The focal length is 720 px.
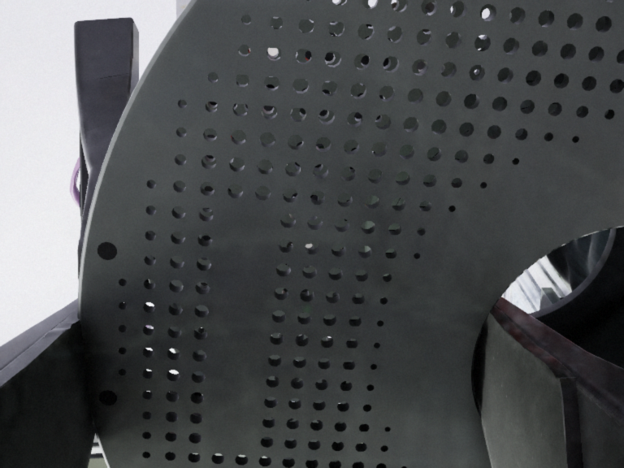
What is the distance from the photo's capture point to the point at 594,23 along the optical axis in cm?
11.3

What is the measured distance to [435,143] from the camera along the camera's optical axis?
0.119m

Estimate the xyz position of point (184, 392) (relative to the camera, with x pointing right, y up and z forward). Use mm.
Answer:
(-24, -30, 135)

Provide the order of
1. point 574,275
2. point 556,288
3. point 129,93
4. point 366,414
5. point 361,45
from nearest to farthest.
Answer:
point 361,45 < point 366,414 < point 129,93 < point 574,275 < point 556,288

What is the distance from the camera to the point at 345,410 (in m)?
0.139

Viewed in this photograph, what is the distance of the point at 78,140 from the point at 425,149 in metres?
0.821

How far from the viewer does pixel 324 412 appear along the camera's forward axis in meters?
0.139

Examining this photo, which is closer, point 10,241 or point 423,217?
point 423,217

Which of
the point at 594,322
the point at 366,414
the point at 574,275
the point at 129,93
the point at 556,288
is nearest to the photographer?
the point at 366,414

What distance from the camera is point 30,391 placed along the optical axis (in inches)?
4.23

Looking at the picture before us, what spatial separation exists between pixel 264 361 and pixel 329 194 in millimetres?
34

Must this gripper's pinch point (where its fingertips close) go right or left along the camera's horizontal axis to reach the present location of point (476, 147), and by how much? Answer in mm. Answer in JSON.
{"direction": "right", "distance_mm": 31}

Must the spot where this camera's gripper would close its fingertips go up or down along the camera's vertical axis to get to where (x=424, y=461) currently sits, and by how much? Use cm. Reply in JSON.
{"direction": "down", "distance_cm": 3.5}

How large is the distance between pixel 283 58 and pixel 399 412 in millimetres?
70

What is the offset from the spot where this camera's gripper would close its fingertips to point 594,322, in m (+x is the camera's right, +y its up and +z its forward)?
(0.085, -0.015, 0.065)

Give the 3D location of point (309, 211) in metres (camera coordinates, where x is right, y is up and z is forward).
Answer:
(0.000, 0.004, 0.123)

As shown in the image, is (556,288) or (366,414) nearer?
(366,414)

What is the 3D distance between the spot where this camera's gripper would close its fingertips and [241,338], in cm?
1.6

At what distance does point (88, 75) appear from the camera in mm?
250

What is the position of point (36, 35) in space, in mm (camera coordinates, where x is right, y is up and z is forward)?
(-314, 226, 824)

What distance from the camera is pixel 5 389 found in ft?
0.324

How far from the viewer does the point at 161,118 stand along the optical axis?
0.380 ft

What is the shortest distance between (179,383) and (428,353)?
0.153ft

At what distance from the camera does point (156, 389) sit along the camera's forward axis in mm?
135

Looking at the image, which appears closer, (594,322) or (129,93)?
(594,322)
